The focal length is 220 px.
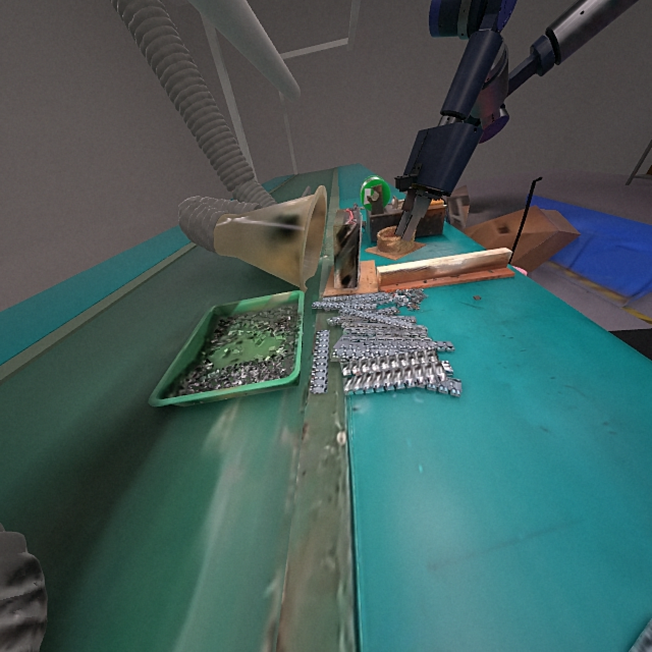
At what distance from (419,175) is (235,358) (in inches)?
17.61

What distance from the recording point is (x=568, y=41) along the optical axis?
1.520 feet

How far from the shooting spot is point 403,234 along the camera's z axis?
45.8 cm

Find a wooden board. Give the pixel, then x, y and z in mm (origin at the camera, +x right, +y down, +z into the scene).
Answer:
(365,272), at (80, -109, 455)

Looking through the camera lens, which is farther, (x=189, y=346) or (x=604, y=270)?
(x=604, y=270)

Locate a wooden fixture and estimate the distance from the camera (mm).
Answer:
(400, 275), 385 mm

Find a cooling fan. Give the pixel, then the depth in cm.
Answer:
(346, 237), 35.4 cm

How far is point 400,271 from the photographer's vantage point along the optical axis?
380mm

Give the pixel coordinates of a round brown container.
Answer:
[387,242]

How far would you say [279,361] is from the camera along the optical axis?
29.5 cm

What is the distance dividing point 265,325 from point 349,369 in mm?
184

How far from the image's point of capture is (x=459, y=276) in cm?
38.5

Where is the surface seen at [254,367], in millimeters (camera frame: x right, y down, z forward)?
(-95, 54, 294)

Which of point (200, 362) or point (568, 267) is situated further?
point (568, 267)

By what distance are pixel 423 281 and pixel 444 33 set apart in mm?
382

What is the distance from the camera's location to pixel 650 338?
637mm

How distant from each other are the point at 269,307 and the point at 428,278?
0.941ft

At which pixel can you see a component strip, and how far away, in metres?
[344,367], 0.258 metres

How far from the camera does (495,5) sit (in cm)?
29.5

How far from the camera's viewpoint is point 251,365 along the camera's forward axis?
1.007 feet

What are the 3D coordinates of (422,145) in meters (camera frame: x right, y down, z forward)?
(0.173, -0.324, 0.400)

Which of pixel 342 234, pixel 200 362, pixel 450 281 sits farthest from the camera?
pixel 450 281
